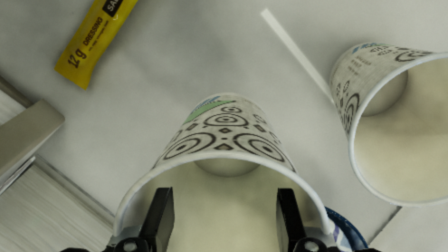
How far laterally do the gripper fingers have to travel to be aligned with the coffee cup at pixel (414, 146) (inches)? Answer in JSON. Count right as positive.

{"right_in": 5.1}

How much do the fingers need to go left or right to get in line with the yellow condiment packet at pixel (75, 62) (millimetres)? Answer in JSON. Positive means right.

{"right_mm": -120}

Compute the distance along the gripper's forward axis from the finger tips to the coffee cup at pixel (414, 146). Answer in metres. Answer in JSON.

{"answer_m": 0.074}

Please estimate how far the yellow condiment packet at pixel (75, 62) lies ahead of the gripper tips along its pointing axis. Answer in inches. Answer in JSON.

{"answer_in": 5.0}

